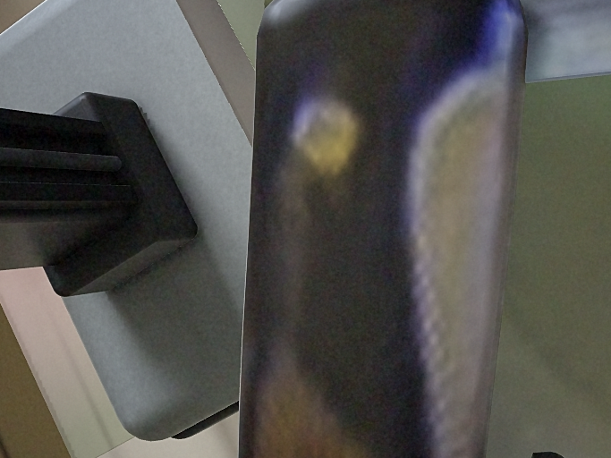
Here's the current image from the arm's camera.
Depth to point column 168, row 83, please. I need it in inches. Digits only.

38.8

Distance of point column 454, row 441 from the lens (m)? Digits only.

0.099

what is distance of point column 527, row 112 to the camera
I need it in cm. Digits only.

24.7

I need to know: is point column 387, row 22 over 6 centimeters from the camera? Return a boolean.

true

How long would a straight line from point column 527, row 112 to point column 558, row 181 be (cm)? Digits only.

1.9

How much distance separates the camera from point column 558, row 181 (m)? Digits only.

0.245

